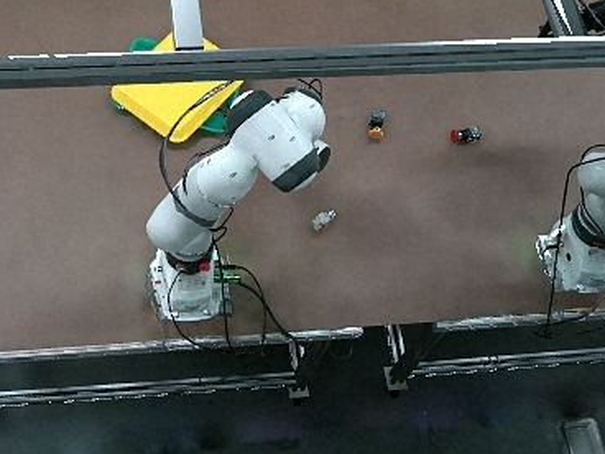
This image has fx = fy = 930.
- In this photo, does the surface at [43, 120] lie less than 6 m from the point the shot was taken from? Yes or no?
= yes
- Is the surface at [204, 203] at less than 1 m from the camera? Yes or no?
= no
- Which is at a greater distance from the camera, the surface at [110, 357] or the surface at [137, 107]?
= surface at [110, 357]
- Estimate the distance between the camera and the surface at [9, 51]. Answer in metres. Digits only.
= 2.60
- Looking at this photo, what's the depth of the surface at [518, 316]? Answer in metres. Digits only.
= 2.48
